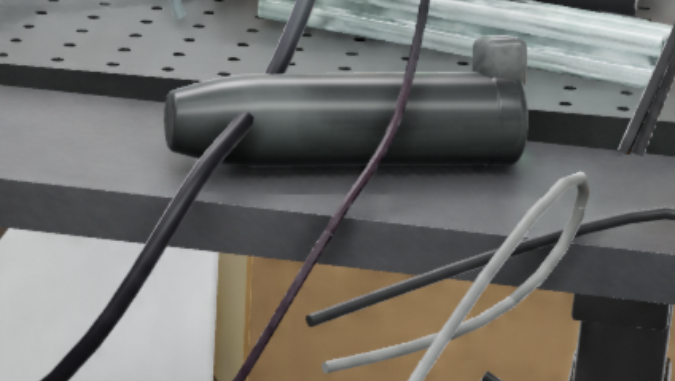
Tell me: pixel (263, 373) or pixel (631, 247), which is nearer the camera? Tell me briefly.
That's pixel (631, 247).
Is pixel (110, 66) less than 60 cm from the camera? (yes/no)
No.
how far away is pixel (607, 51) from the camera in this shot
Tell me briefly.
I'd say 142 cm.
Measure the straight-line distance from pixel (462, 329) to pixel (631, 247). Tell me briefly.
About 9 cm.
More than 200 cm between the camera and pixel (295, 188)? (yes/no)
No.
